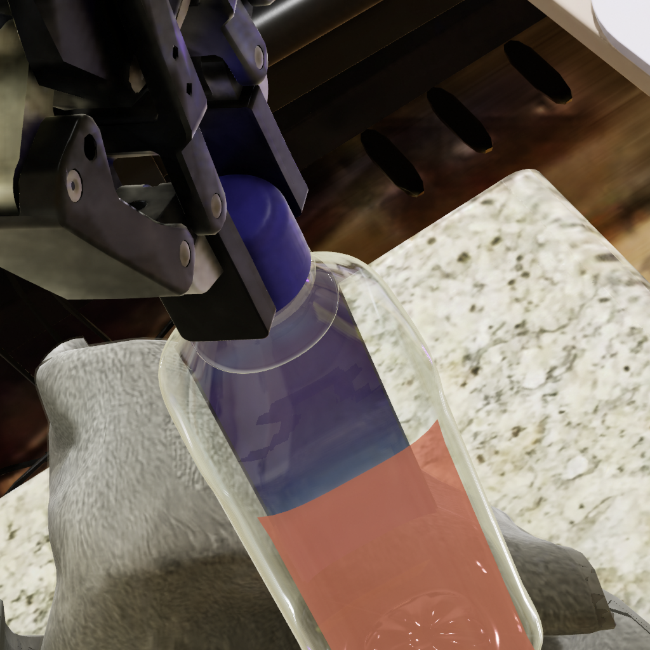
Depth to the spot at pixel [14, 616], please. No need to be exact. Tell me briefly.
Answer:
1.0m, roughly.
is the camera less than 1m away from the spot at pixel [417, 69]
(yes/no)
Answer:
No.
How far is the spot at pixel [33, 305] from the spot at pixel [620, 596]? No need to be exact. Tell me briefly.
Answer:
My estimate is 1.4m.
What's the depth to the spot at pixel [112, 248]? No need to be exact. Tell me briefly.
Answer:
It's roughly 0.4m from the lens.
